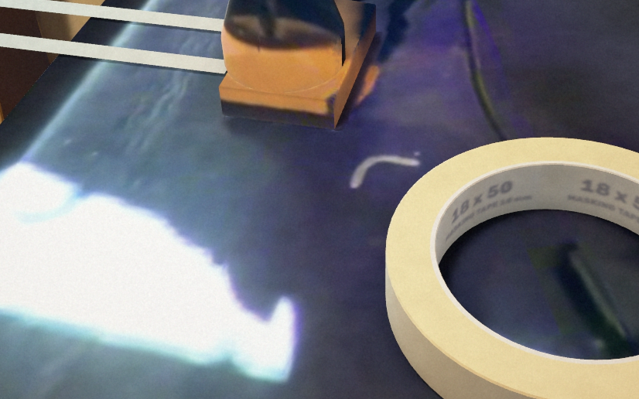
### If I'm looking through this camera, how far away is the black lamp at (286, 24)? [m]
About 0.310 m.

### What's the distance to the spot at pixel (341, 104) from the camera position? [m]
About 0.332 m.

### Depth-wise, the spot at pixel (629, 178) or the spot at pixel (609, 366): which comes first?
The spot at pixel (609, 366).

### From the camera, how far is the spot at pixel (556, 196)? [m]
About 0.287 m.

### What depth would a depth sensor at the camera report for the spot at pixel (260, 58)? [m]
About 0.315 m.

### From where this photo was taken, how far away is the spot at pixel (435, 189)? [m]
About 0.272 m.

### Is the spot at pixel (610, 148) out past 0.7 m from the camera?
No.

